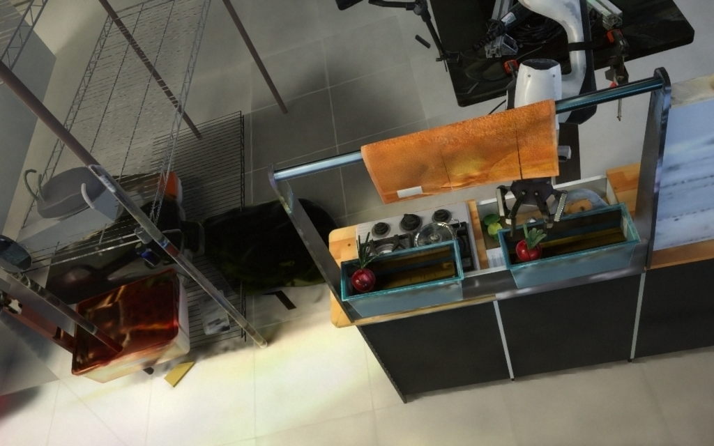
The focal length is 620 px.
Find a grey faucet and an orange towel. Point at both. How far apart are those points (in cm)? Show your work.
Grey faucet: at (599, 201), depth ~ 128.3 cm
Orange towel: at (404, 166), depth ~ 110.8 cm
Offset in the image plane ~ 41.7 cm
Depth offset = 128.3 - 110.8 = 17.5 cm
Straight-line distance = sqrt(offset in the image plane**2 + depth offset**2) = sqrt(41.7**2 + 17.5**2) = 45.2 cm
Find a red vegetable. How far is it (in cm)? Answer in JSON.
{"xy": [366, 277], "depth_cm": 135.1}
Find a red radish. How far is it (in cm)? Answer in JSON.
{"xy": [528, 251], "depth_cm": 127.5}
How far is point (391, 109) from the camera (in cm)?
275.0
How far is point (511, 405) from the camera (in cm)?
184.3
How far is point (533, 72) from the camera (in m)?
1.170
